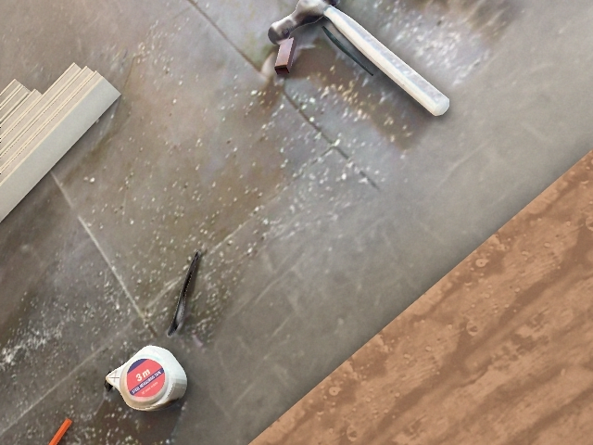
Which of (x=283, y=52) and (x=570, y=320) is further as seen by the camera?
(x=283, y=52)

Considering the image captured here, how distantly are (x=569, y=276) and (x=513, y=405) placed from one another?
0.402 ft

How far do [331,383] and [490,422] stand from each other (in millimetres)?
141

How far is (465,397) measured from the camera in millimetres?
488

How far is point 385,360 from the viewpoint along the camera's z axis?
1.693 feet

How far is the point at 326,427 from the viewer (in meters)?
0.511

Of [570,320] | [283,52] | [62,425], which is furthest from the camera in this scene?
[283,52]

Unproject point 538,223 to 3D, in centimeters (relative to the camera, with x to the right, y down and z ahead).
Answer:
(22.3, 0.1, 51.9)

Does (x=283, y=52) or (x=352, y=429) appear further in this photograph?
(x=283, y=52)

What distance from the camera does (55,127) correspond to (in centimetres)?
69.7

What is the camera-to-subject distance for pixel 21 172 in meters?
0.701

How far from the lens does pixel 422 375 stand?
0.503 meters

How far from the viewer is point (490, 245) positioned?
20.63 inches

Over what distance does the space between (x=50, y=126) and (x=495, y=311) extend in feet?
1.857

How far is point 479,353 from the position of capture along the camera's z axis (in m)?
0.496

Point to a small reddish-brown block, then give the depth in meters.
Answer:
[289, 44], 0.674 meters

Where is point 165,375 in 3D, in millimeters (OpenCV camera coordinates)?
(-130, 151, 558)

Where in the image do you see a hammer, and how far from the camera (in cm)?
[314,8], 66.6 cm

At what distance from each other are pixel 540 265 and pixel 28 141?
603 mm
